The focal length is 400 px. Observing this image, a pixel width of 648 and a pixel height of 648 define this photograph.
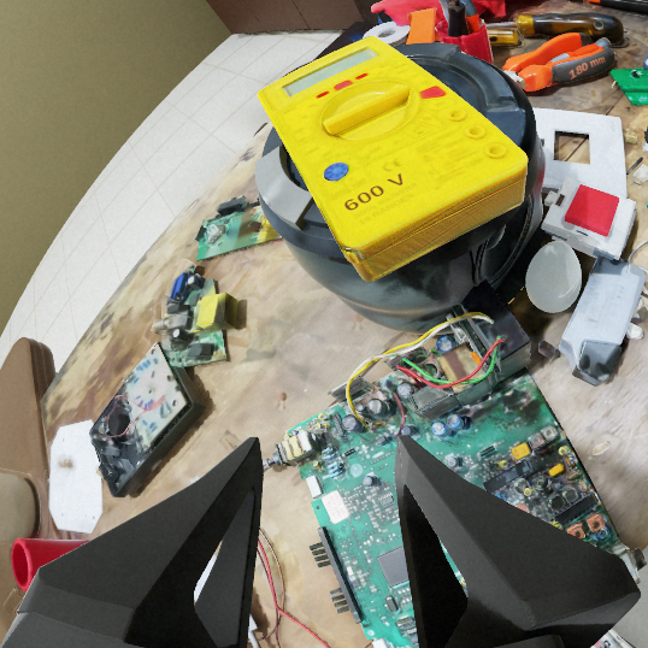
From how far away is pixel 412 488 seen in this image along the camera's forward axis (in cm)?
8.9

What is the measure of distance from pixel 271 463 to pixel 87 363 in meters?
0.307

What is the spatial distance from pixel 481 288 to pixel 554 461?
4.16 inches

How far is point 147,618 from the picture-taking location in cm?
3.7

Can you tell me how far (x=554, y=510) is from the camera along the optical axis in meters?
0.170

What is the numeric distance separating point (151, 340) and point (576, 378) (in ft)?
1.204

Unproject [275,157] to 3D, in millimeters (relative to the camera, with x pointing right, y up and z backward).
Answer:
(-26, 88, -199)

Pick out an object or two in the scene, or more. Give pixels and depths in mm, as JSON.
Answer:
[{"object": "green circuit board", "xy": [236, 224], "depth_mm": 373}, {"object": "open black box", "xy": [146, 435], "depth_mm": 298}, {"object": "yellow multimeter", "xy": [455, 176], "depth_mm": 123}]

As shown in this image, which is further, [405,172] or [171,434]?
[171,434]

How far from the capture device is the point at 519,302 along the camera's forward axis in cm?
23.2

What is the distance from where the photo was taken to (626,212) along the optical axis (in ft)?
0.664

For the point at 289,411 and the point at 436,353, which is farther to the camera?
the point at 289,411

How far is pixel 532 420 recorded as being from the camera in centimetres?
20.1

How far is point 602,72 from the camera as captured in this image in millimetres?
260

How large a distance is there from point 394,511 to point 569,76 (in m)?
0.378

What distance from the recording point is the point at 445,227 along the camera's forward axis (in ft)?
0.432

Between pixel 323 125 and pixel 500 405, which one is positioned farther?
pixel 500 405

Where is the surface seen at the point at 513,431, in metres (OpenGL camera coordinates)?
(0.107, -0.061, -0.204)
